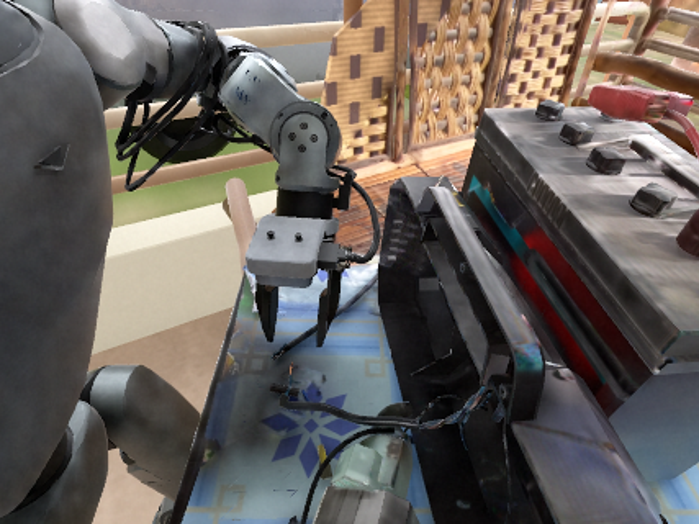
1. Distance of the black cable @ column 357, row 418 from the lens?
0.316 meters
2. Which is closest to the camera between the red clamp @ column 616, row 102 and the point at column 483, row 203?
the red clamp @ column 616, row 102
3. Find the depth of the point at column 470, row 347.
0.252 meters
4. how far away is the point at column 572, row 203 from the camera in this shot
0.277 meters
5. Less than 0.2 meters between the lens and the point at column 69, row 454? Yes or no?
no
6. What is the depth value of the point at column 657, row 236?
0.258 meters
